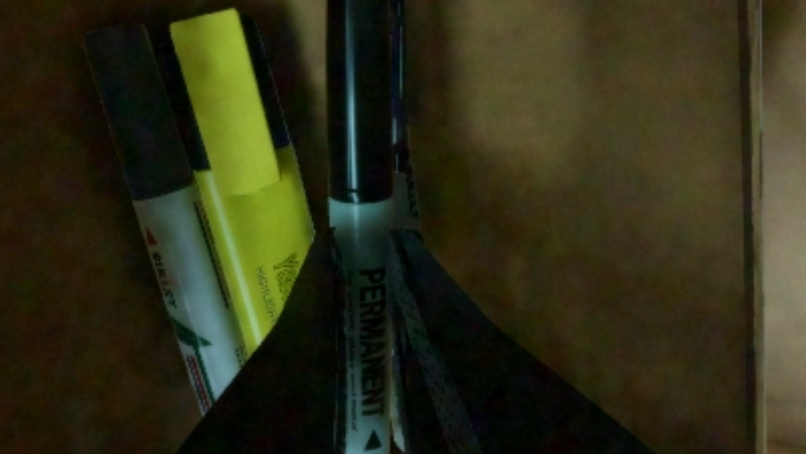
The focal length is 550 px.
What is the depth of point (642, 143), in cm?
7.7
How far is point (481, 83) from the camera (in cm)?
11.0
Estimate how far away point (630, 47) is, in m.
0.076
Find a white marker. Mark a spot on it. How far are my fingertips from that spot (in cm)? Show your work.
Where the fingertips would meet: at (363, 259), depth ≈ 10.8 cm
White marker: at (169, 236), depth ≈ 12.6 cm
Forward = object depth - fingertip depth = 12.6 - 10.8 = 1.8 cm
Right of the fingertips ≈ -4.3 cm
Down from the fingertips ≈ -0.3 cm
Distance = √(forward² + right² + down²) = √(1.8² + (-4.3)² + (-0.3)²) = 4.7 cm
